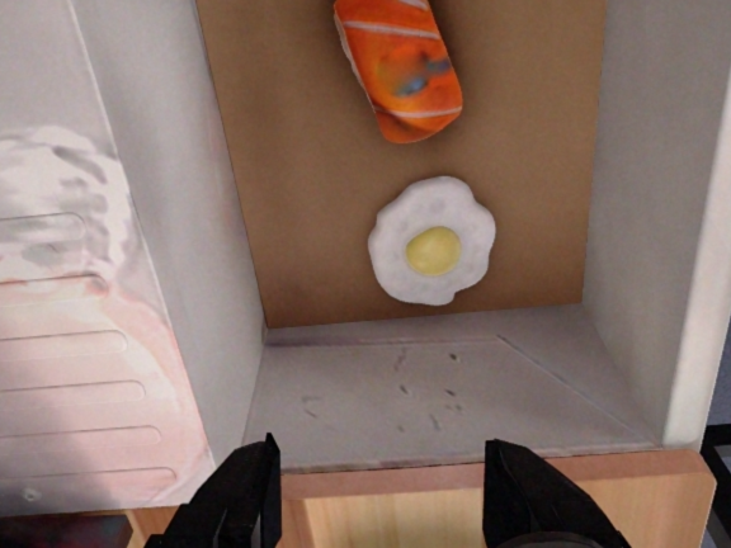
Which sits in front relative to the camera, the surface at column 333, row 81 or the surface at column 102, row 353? The surface at column 102, row 353.
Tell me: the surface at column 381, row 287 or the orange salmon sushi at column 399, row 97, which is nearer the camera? The orange salmon sushi at column 399, row 97.
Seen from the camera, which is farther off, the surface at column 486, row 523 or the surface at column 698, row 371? The surface at column 698, row 371.
